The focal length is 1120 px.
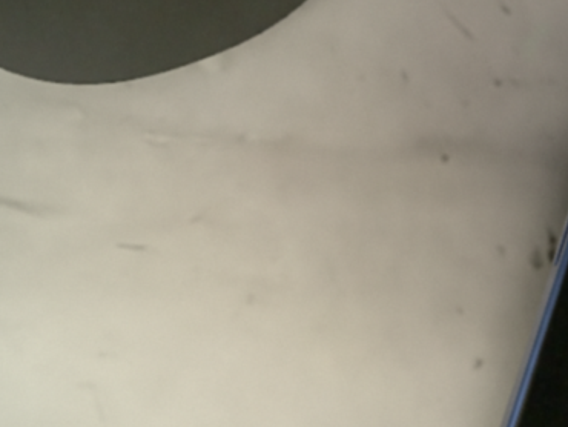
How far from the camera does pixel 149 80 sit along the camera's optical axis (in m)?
0.189

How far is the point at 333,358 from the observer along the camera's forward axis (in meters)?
0.191

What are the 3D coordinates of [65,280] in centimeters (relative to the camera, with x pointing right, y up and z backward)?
(-3.7, -1.1, -19.4)

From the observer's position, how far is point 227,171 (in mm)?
189

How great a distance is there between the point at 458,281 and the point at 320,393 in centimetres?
3.1

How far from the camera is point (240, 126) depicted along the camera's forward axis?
0.188 meters

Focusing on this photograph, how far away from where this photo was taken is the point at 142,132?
0.623ft

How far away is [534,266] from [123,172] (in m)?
0.071

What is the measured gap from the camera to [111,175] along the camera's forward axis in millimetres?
191

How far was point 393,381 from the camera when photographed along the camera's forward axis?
0.626 feet

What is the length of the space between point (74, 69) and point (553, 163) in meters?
0.080

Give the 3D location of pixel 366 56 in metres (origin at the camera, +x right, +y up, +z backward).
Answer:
(0.014, 0.026, -0.185)

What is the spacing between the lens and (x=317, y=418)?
0.193 metres

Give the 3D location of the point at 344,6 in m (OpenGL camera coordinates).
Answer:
(0.010, 0.034, -0.184)

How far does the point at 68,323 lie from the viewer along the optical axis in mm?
195
